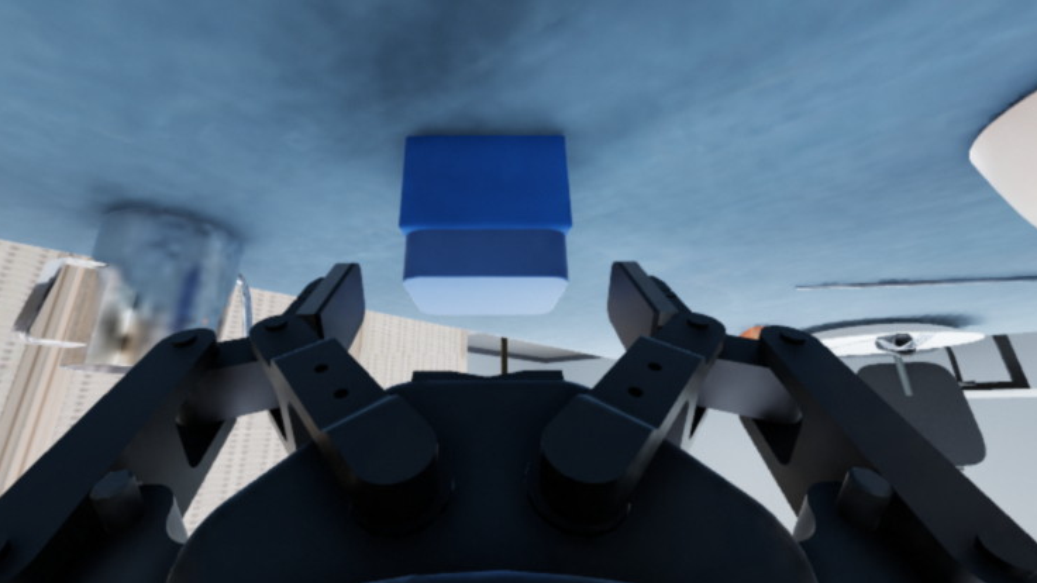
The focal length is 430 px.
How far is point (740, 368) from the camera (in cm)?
9.7
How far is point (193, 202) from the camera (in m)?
0.221
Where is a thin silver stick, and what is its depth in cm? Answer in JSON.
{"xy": [831, 286], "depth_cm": 35.9}
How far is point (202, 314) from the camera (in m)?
0.229
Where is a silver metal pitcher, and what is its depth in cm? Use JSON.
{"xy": [141, 251], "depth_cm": 21.8}
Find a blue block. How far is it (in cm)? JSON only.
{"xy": [476, 207], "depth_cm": 15.6}
